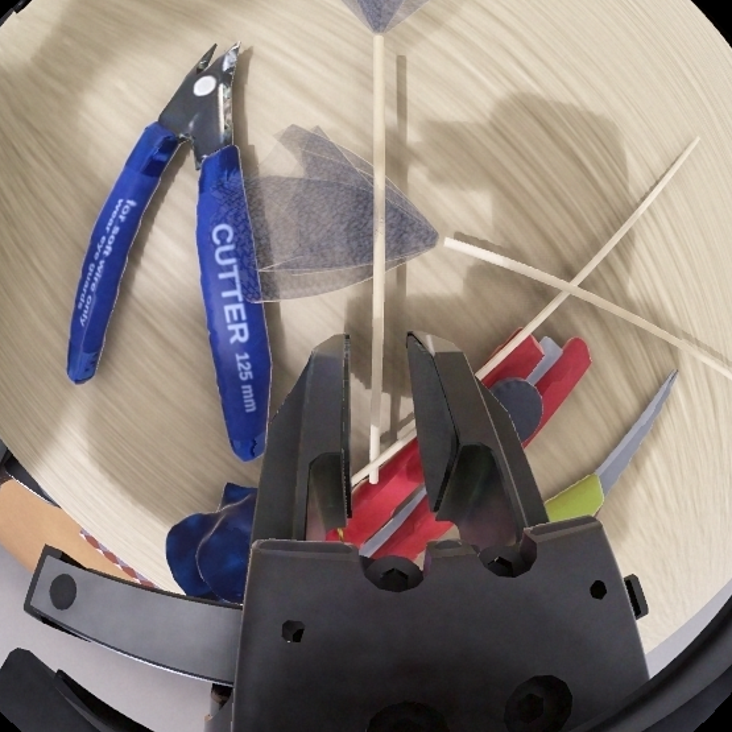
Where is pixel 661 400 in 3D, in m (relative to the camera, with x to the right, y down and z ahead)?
(0.134, 0.015, 0.114)

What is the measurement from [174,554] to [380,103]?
0.495 feet

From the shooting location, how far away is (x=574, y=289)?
0.088m

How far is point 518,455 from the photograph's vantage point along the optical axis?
0.058m

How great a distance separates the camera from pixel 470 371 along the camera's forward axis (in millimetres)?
68

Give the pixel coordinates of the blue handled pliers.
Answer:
(251, 354)

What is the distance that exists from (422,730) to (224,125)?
124 millimetres

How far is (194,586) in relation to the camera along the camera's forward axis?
9.1 cm

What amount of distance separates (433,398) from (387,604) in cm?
5.0

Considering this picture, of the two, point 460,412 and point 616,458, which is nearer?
point 460,412

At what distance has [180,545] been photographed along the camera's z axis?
0.095 m

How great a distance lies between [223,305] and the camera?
0.090m

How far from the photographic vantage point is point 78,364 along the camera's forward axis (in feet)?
0.307

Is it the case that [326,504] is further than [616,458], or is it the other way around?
[616,458]

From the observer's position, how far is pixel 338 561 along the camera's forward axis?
2.5cm

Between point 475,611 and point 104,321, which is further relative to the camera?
point 104,321

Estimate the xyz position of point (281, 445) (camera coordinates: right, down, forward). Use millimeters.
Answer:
(-16, 15, 62)
